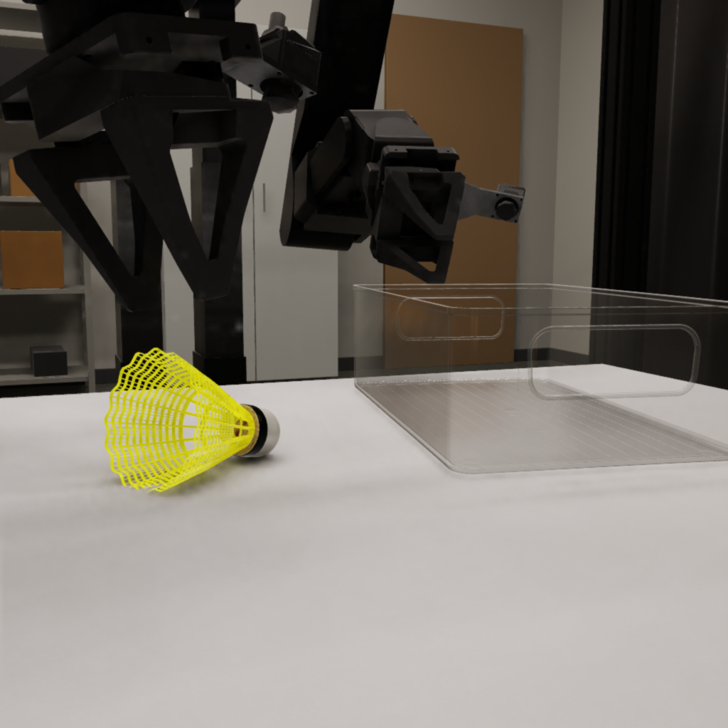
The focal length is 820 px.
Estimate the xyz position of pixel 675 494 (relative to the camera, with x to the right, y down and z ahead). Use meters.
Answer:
(0.131, 0.055, 0.345)

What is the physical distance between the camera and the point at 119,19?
27.8 centimetres

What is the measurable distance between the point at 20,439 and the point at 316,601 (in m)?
0.265

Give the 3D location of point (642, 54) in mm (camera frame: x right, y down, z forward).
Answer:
(548, -610, 1611)

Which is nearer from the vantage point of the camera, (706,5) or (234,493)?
(234,493)

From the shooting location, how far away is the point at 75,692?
19.0 centimetres

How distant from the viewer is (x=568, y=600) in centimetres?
24.0

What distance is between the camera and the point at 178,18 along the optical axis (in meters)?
0.292

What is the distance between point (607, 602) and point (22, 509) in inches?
8.75

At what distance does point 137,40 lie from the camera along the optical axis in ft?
0.919

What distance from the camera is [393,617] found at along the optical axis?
22.9 cm

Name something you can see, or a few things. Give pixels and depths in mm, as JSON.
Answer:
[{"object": "yellow shuttlecock", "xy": [245, 429], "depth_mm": 379}, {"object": "clear plastic bin", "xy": [557, 360], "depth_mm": 610}]

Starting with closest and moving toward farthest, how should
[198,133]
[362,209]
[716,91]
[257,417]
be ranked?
[198,133] < [257,417] < [362,209] < [716,91]

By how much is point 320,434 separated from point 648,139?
1417 mm

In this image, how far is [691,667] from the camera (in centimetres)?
20.2

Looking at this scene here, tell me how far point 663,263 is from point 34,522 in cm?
201.9

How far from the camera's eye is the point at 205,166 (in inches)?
36.65

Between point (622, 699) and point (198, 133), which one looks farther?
point (198, 133)
